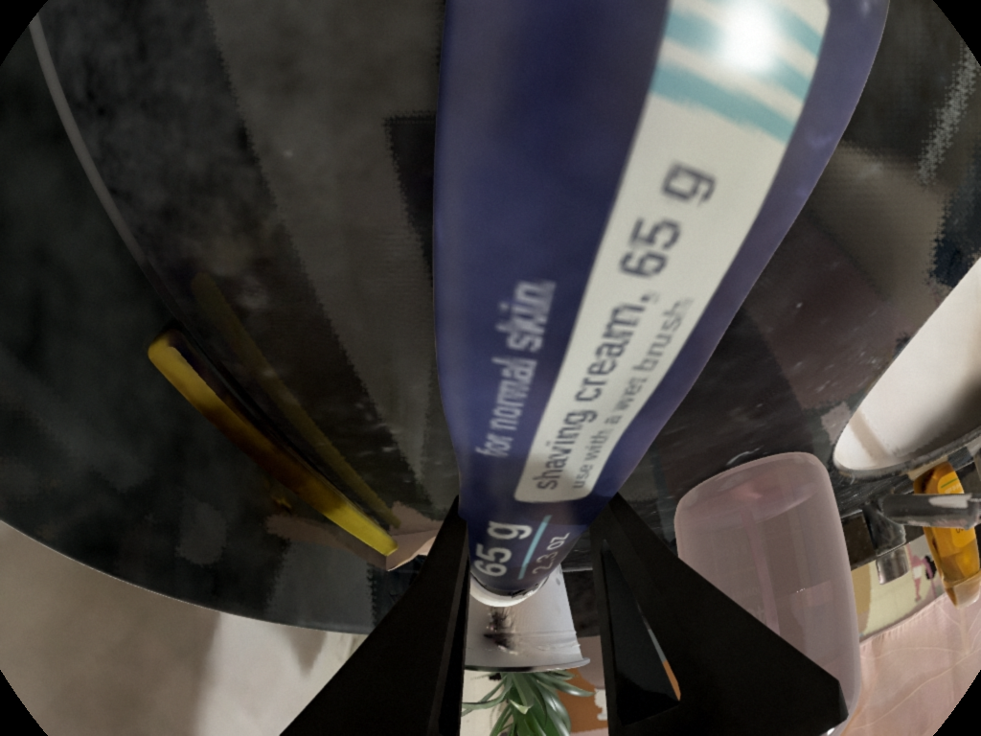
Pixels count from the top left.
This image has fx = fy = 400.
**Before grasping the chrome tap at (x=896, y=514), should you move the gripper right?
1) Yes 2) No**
1

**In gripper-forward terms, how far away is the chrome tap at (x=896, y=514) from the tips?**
25 mm

